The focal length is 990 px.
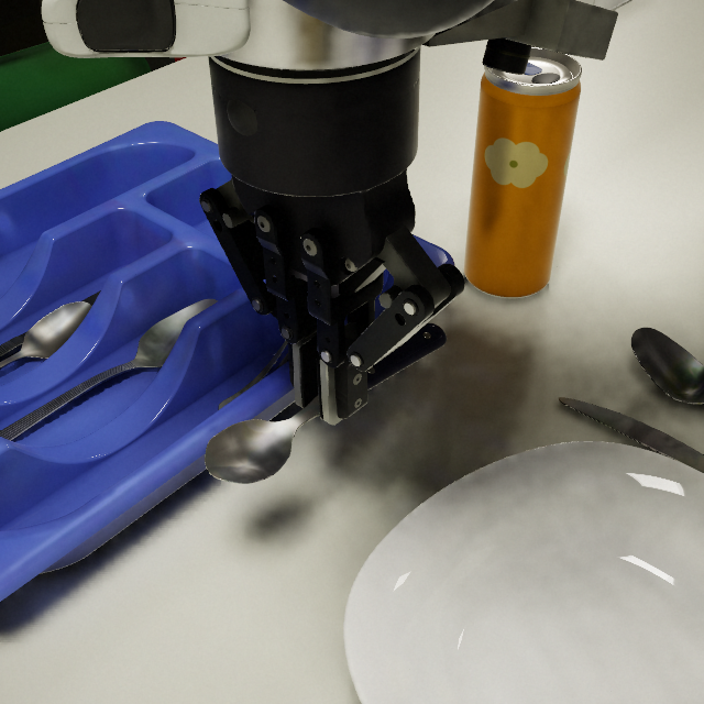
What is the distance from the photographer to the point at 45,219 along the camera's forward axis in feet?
2.239

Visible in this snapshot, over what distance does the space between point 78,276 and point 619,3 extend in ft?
2.260

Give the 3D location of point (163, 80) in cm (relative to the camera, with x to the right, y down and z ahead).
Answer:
(-17.1, -24.6, 89.3)

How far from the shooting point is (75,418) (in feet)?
1.802

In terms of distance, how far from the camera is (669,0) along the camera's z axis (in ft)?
3.461

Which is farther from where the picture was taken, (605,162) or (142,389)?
(605,162)

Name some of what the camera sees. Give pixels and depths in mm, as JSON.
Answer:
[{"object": "orange drink can", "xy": [528, 108], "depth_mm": 552}, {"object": "knife", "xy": [598, 414], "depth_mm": 552}, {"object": "spoon", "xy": [230, 448], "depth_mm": 430}]

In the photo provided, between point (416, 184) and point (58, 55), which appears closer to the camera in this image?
point (416, 184)

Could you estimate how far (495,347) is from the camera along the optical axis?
0.602 metres

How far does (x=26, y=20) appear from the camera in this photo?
1.859m

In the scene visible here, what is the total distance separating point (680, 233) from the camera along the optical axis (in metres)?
0.701

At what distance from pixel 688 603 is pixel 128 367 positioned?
1.069ft

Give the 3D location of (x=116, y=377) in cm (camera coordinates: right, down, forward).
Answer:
(-13.8, 1.5, 57.6)

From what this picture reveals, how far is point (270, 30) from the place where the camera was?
302 mm

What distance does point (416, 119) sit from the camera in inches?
13.96

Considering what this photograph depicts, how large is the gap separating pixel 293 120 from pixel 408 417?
0.259 m

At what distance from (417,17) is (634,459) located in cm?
33.0

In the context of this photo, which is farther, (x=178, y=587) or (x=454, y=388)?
(x=454, y=388)
